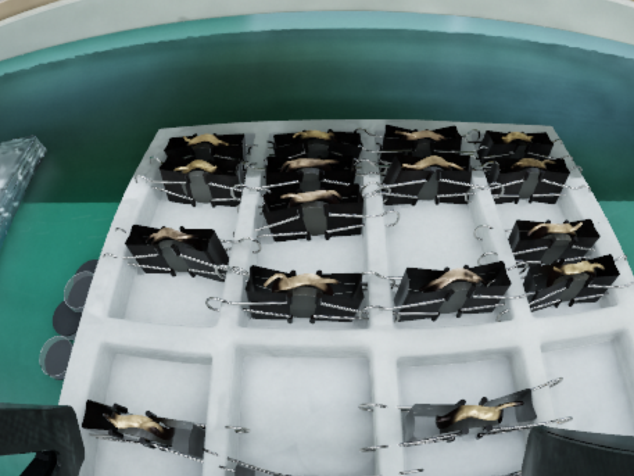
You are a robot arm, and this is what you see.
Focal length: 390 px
### The spot at pixel (383, 374) and the spot at pixel (100, 189): which one is nearer to the camera? Use a full sentence.
Comparing the spot at pixel (383, 374) and the spot at pixel (100, 189), the smaller distance from the camera belongs to the spot at pixel (383, 374).

### please estimate depth for the spot at pixel (54, 79)
Use a full sentence.
In camera coordinates, the spot at pixel (54, 79) has a depth of 61.3cm.

### Depth-wise, which is further back, the spot at pixel (186, 279) or the spot at pixel (79, 250)? Use a full sentence.
Between the spot at pixel (186, 279) and the spot at pixel (79, 250), the one lying at greater depth is the spot at pixel (79, 250).

### what is distance of the spot at pixel (443, 397) to the camera
Use a full sentence.
The distance from the camera to the spot at pixel (443, 397) is 24.3cm.

